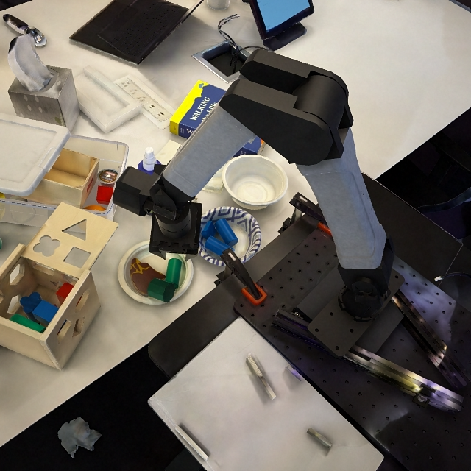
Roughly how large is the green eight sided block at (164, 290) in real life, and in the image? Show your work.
Real size ≈ 5.3 cm
Opposite edges: (148, 285), (174, 294)
Size in pixels = √((174 − 148)² + (294 − 285)²) = 28 px
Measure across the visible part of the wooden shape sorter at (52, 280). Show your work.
Real size ≈ 27.9 cm
Opposite edges: (23, 354), (81, 209)
Size in pixels = √((81 − 23)² + (354 − 209)²) = 156 px
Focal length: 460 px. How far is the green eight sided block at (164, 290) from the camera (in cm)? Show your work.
Depth = focal length × real size / size in pixels = 460 × 5.3 / 28 = 87.1 cm
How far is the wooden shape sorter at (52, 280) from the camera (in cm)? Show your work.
Depth = focal length × real size / size in pixels = 460 × 27.9 / 156 = 82.3 cm
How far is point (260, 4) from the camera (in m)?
1.367
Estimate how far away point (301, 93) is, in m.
0.487
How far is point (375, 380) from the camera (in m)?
0.722
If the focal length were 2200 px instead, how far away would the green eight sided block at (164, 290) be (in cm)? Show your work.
Depth = focal length × real size / size in pixels = 2200 × 5.3 / 28 = 416.4 cm
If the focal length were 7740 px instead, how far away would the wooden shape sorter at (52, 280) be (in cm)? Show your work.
Depth = focal length × real size / size in pixels = 7740 × 27.9 / 156 = 1384.3 cm
